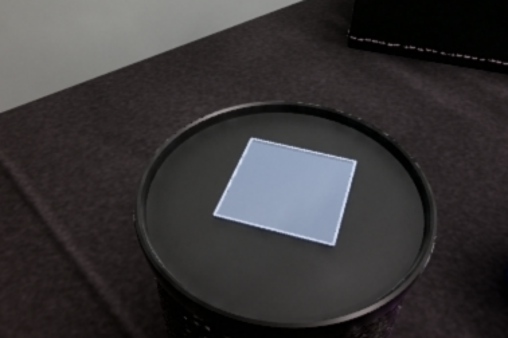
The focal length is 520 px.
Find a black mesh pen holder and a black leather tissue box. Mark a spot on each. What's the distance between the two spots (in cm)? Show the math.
Black mesh pen holder: at (219, 219), depth ≈ 14.5 cm
Black leather tissue box: at (501, 31), depth ≈ 36.6 cm
Gap in the image plane ≈ 21.1 cm
Depth gap = 36.6 - 14.5 = 22.1 cm
Straight-line distance = sqrt(gap in the image plane^2 + depth gap^2) = sqrt(21.1^2 + 22.1^2) = 30.6 cm
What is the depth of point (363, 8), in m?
0.38
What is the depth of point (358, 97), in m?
0.36
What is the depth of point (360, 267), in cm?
13.5
